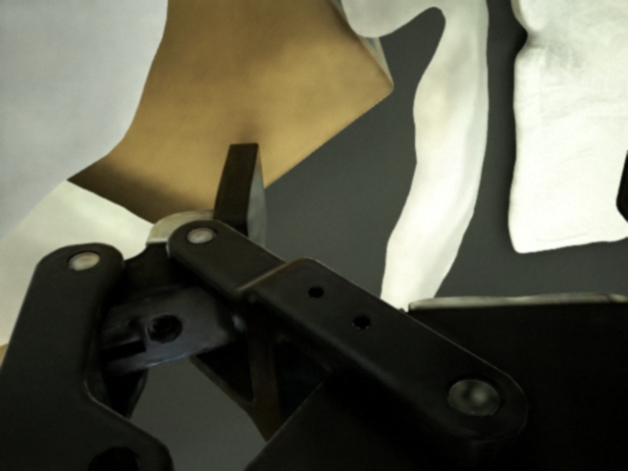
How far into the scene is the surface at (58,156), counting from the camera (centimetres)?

Roughly 6.0 centimetres

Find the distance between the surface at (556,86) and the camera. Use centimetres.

Roughly 42.0 centimetres

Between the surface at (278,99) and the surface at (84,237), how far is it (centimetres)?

Roughly 5.8 centimetres

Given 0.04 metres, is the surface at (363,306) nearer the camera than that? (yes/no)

No

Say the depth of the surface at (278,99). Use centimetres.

Roughly 16.5 centimetres

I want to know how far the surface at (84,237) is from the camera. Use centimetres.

Roughly 16.4 centimetres

